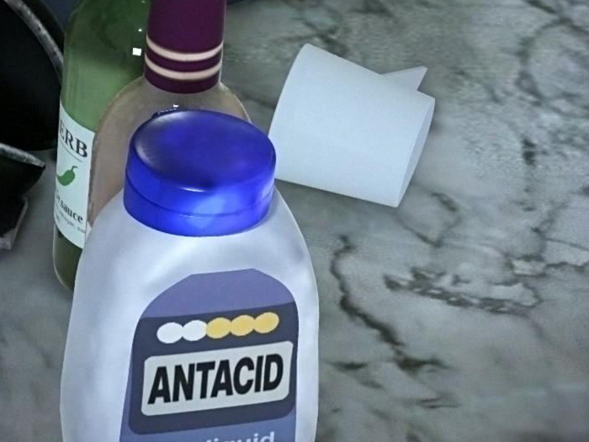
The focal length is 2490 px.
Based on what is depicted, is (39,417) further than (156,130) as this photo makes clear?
Yes

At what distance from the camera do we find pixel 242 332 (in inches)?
26.25

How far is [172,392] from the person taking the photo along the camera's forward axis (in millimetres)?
671

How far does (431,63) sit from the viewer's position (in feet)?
3.200

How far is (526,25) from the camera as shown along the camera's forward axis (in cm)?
100.8

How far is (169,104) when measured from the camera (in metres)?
0.714

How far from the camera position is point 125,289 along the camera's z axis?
0.653 meters

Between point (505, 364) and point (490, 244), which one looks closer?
point (505, 364)

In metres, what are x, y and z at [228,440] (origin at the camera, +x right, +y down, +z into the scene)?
(-0.018, 0.061, 0.687)

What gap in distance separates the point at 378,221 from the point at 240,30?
138 mm

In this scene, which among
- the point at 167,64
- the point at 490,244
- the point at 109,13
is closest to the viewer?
the point at 167,64

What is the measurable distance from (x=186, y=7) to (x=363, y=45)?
0.291m

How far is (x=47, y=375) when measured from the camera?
788 mm

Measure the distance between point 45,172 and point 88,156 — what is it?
99 millimetres

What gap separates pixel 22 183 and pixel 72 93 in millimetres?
67

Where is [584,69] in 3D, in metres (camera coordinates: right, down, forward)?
(0.115, -0.060, 0.983)

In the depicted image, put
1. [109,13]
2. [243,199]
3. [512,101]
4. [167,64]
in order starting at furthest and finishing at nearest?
1. [512,101]
2. [109,13]
3. [167,64]
4. [243,199]

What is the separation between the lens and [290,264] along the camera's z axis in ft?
2.174

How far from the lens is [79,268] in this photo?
67.9 centimetres

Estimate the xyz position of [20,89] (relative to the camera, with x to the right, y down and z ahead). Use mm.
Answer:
(-98, -47, 887)

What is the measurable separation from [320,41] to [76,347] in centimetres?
32.6

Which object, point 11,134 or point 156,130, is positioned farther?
point 11,134

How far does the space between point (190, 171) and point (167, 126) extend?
0.021 metres
